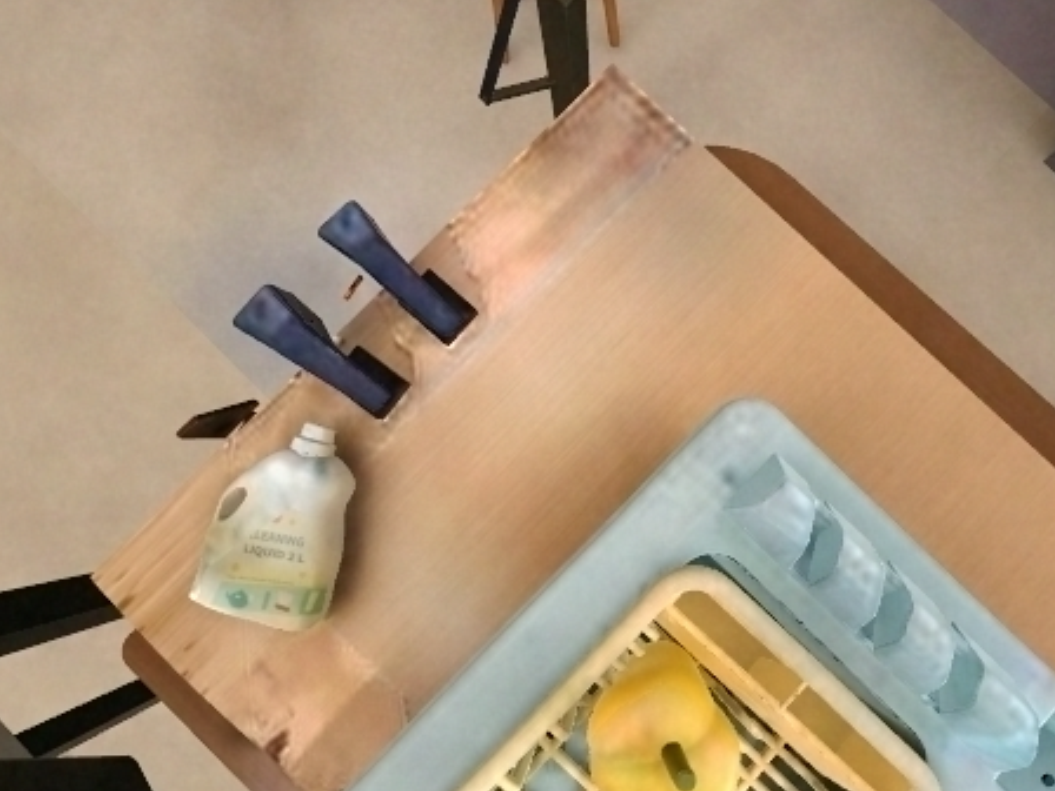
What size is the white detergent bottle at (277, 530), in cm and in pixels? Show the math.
Real span ≈ 9.4 cm
Edges: (253, 620), (308, 421)
Span in pixels = √((308 - 253)² + (620 - 421)²) = 206 px
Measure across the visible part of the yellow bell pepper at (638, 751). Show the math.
Real span ≈ 4.8 cm
Edges: (593, 779), (717, 705)
Span in pixels = √((717 - 593)² + (779 - 705)²) = 144 px
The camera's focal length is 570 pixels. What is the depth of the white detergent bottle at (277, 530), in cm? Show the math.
Distance from the camera = focal length · real span / span in pixels = 570 · 9.4 / 206 = 26.0 cm
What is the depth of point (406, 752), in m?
0.205
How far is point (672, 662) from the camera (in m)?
0.203
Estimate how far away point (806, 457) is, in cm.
21.3
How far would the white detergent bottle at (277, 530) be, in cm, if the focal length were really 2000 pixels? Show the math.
Distance from the camera = focal length · real span / span in pixels = 2000 · 9.4 / 206 = 91.3 cm
